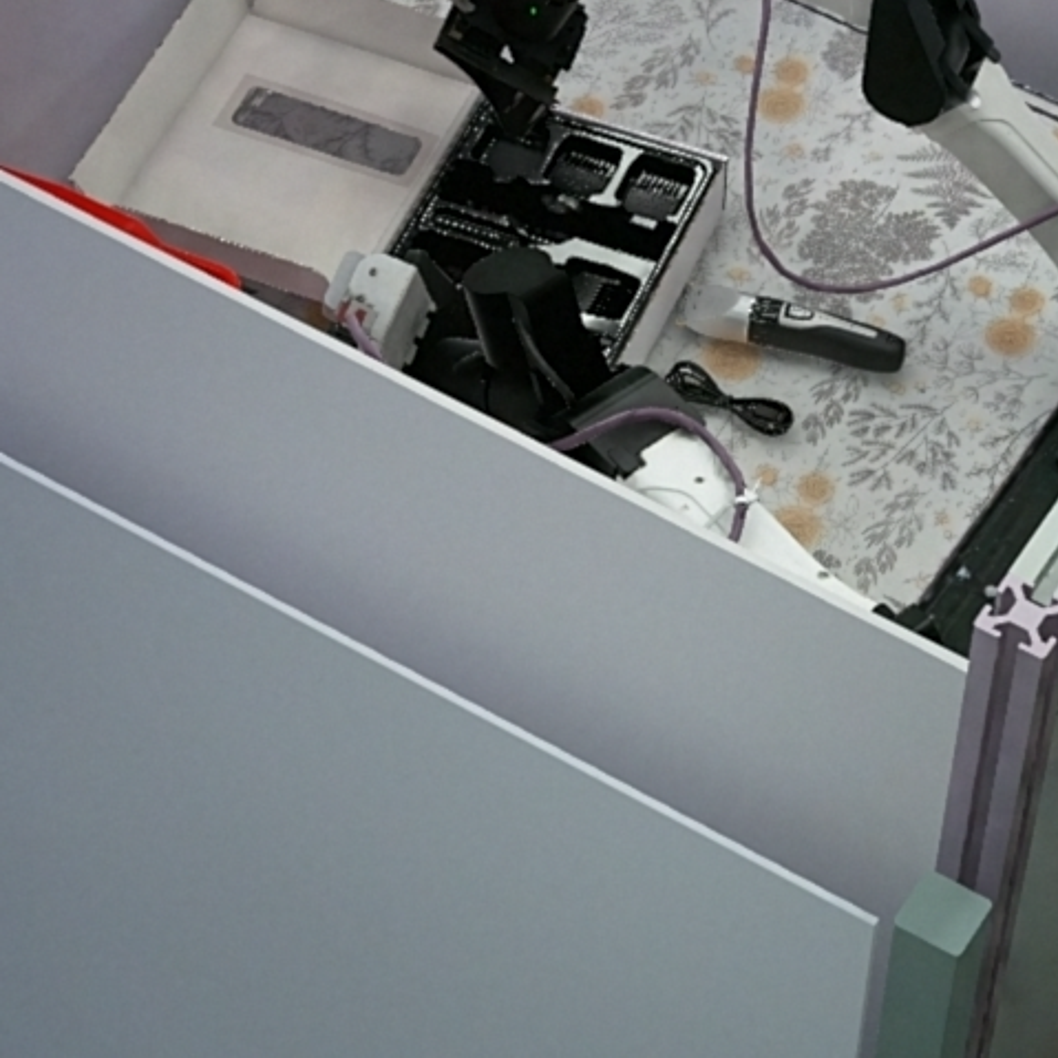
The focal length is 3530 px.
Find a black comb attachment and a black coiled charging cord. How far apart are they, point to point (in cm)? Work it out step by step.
Black comb attachment: pixel (648, 208), depth ≈ 278.7 cm
Black coiled charging cord: pixel (776, 414), depth ≈ 269.7 cm
Gap in the image plane ≈ 18.9 cm
Depth gap = 278.7 − 269.7 = 9.0 cm
Straight-line distance = √(gap in the image plane² + depth gap²) = √(18.9² + 9.0²) = 20.9 cm
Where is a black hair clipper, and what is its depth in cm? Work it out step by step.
Location: (747, 308)
Opposite edges: (682, 303), (905, 354)
Apparent size = √((905 − 682)² + (354 − 303)²) = 229 px
True size ≈ 17.9 cm
Distance = focal length × true size ÷ apparent size = 3530 × 17.9 ÷ 229 = 275.9 cm
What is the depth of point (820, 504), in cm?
265.8
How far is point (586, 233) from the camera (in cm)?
279.6
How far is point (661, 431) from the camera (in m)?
2.104
